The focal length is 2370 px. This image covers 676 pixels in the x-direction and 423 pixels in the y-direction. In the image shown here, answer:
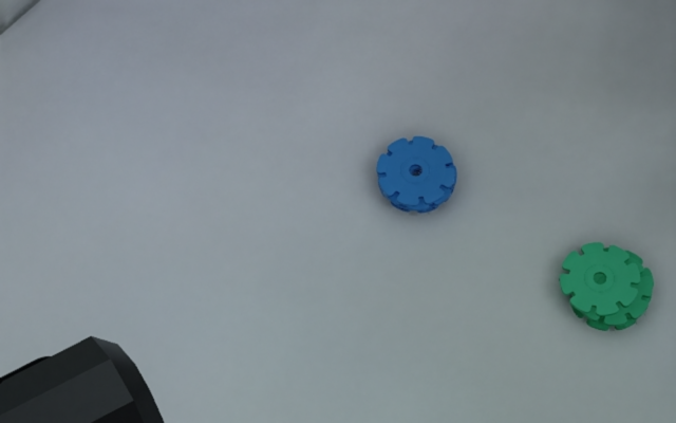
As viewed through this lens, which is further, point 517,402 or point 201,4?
point 201,4

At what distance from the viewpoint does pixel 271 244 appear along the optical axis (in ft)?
3.276

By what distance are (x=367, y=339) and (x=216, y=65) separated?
0.484 feet

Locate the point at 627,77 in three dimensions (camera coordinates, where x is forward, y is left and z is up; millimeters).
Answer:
(1033, -126, 58)

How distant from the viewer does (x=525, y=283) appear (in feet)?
3.242

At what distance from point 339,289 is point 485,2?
154 mm

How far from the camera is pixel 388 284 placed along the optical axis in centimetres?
98.9

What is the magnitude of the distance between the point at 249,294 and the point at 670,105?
20.1 cm

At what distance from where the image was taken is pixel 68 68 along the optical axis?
1040 mm

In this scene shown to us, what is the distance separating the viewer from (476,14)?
104.9 centimetres

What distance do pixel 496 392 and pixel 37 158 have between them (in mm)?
223

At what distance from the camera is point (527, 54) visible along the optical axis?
3.409ft

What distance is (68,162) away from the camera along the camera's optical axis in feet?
3.342

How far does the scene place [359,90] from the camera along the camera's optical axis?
3.386 feet

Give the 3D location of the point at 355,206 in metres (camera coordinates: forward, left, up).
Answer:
(1.006, -0.007, 0.002)

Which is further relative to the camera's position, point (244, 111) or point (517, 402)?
point (244, 111)
